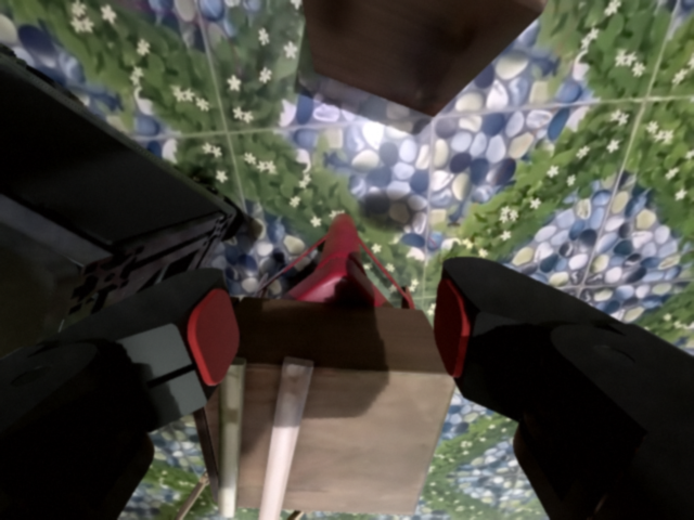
Q: Estimate how far from the lens the red plastic stool at x=331, y=273 is.
A: around 11.0in
Q: Let me know the depth of the thin tan stick at x=235, y=373.
A: around 7.0in
Q: Would the broad pale stick at x=291, y=378 be more than 4.4in from the camera in this shot? Yes or no?
A: yes
